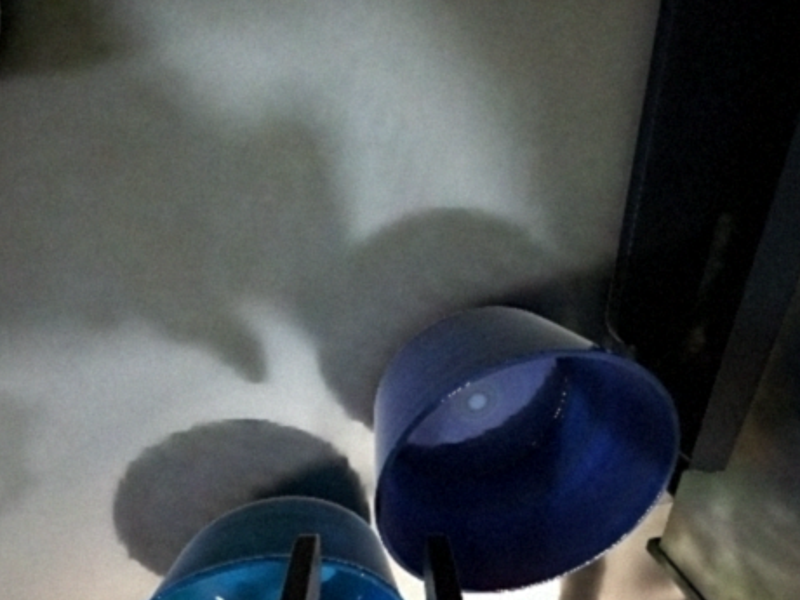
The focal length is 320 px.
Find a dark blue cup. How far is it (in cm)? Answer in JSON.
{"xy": [552, 466], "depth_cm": 15.4}
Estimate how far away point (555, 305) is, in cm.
14.4
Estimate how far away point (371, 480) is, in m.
0.165
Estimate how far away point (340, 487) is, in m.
0.164
